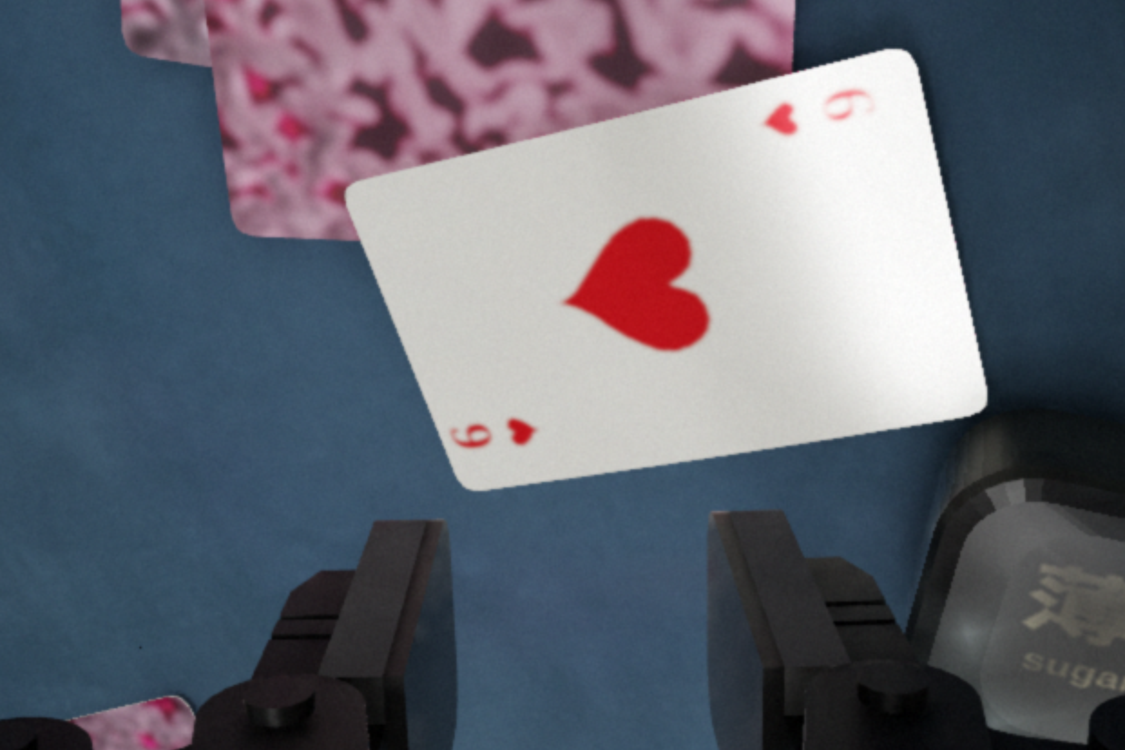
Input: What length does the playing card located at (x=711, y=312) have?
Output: Roughly 3.4 inches at its longest.
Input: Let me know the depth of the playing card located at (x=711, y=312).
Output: Its depth is about 9.5 inches.
